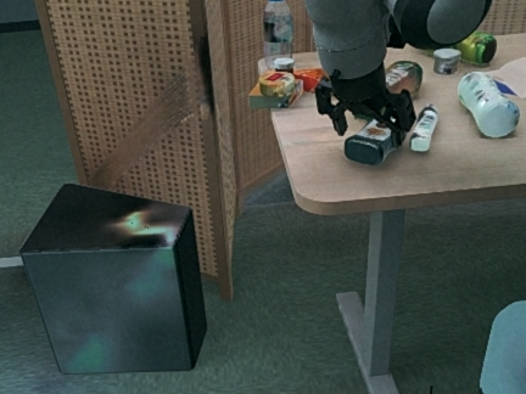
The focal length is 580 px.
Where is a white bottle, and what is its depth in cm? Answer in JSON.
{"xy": [481, 101], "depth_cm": 95.8}
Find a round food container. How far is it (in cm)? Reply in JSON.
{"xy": [284, 80], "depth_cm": 108.8}
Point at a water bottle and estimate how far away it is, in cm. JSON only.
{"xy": [275, 34], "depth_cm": 126.7}
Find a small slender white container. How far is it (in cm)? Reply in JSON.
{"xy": [427, 111], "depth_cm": 99.6}
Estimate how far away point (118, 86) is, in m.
1.548
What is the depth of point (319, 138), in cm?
100.4
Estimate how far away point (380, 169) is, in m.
0.894
